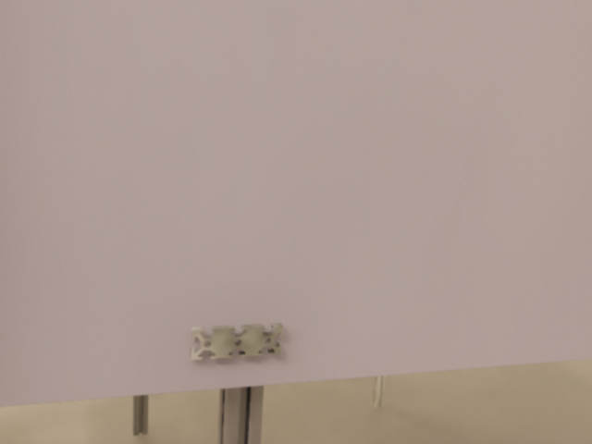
sensor-to-spot at column 268, row 217 distance (inches): 24.7
farthest of the spot at column 488, row 215 and the spot at column 206, row 99: spot at column 488, row 215
the spot at column 4, row 239 observed depth (inches): 22.0
straight-line distance the spot at column 488, row 215 to the spot at column 167, row 105 (inches): 14.2
